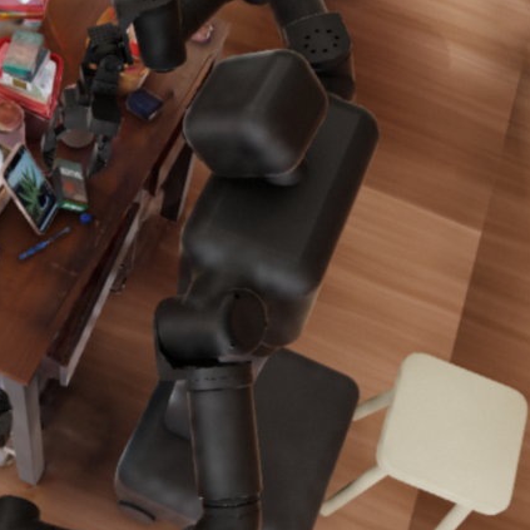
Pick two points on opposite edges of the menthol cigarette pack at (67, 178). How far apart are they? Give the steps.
True size: about 9.7 cm
Opposite edges: (65, 160), (73, 210)
Apparent size = sqrt((73 - 65)^2 + (210 - 160)^2) = 51 px
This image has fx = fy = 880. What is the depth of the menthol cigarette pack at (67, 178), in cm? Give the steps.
Distance = focal length * true size / apparent size = 880 * 9.7 / 51 = 167.4 cm
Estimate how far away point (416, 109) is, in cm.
285.6
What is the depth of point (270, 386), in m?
2.077
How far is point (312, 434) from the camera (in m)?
2.038
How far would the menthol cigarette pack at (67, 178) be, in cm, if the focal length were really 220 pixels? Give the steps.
Distance = focal length * true size / apparent size = 220 * 9.7 / 51 = 41.8 cm
